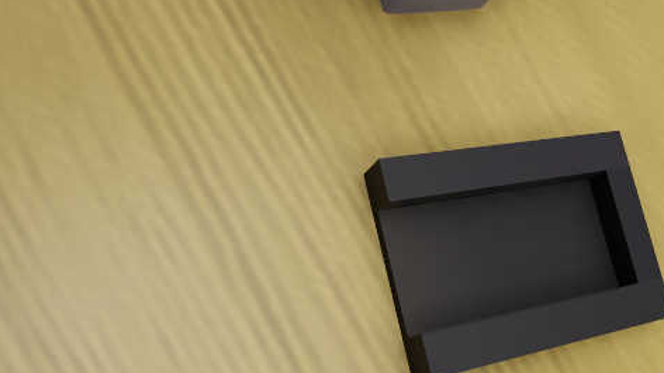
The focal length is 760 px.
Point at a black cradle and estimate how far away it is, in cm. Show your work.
Pixel: (566, 272)
Opposite edges: (489, 145), (543, 350)
Span in the image = √((543 − 489)² + (350 − 145)²) = 212 px
Actual span ≈ 5.7 cm
Depth = focal length × actual span / span in the image = 760 × 5.7 / 212 = 20.4 cm
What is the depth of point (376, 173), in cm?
19.5
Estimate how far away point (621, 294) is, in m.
0.212
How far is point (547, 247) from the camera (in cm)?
21.7
